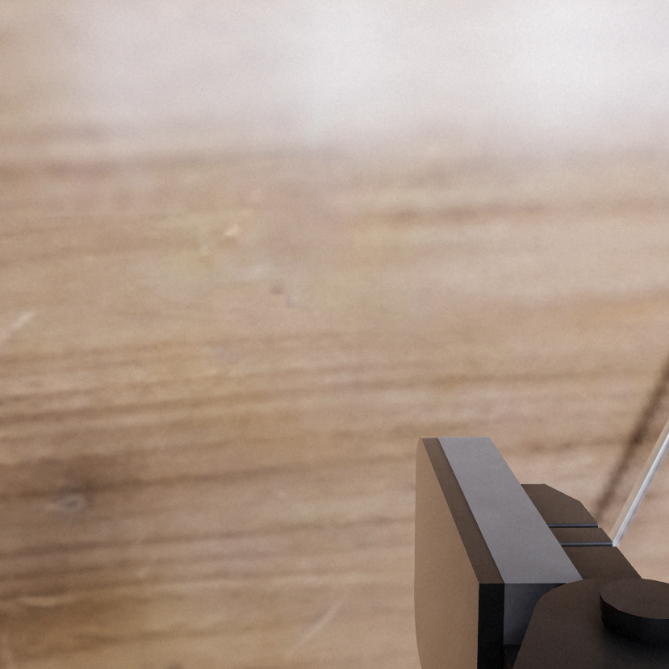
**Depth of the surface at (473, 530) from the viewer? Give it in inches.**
2.7

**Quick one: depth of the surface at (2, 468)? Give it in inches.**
8.5

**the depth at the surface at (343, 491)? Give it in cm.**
21.8

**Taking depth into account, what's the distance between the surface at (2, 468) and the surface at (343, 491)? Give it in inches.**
3.0

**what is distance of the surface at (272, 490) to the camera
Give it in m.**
0.217

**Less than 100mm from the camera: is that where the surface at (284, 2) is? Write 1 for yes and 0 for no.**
0

